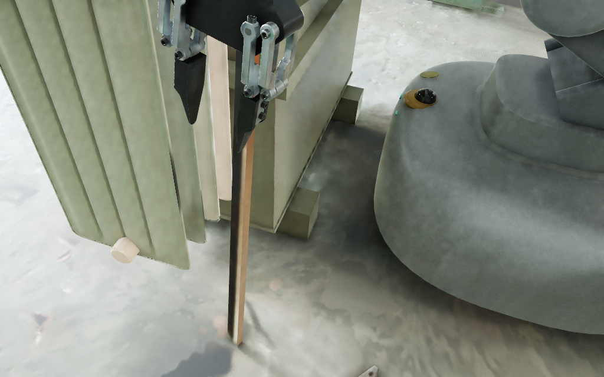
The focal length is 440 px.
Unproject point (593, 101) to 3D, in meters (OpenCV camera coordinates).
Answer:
(0.424, -0.127, 0.640)

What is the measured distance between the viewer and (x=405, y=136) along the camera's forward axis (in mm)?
768

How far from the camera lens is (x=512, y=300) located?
0.707 meters

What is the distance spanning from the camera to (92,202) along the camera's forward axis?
1.968ft

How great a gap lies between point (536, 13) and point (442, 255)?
370 millimetres

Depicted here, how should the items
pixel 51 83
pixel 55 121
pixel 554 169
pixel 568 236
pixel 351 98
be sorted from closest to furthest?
pixel 51 83
pixel 55 121
pixel 568 236
pixel 554 169
pixel 351 98

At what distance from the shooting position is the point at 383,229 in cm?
82.7

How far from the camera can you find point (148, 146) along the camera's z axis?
488 millimetres

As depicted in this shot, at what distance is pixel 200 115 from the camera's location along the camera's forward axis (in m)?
0.574

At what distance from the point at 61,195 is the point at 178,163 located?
18.7 centimetres

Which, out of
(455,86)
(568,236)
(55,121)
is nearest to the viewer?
(55,121)

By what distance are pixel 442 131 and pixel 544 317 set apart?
13.60 inches

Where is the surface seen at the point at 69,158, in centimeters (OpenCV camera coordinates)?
(-29.1, -3.7, 55.0)

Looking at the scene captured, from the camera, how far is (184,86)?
32.4 centimetres

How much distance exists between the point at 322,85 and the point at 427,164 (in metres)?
0.306

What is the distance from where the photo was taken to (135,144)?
492mm

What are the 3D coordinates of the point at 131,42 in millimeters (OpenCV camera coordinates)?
(-155, -133, 401)

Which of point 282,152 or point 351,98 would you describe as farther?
point 351,98

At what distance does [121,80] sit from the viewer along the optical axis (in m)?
0.434

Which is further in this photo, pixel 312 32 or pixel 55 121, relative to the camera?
pixel 312 32

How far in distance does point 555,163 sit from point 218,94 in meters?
0.534

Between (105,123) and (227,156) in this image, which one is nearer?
(105,123)

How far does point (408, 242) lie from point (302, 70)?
34.3cm
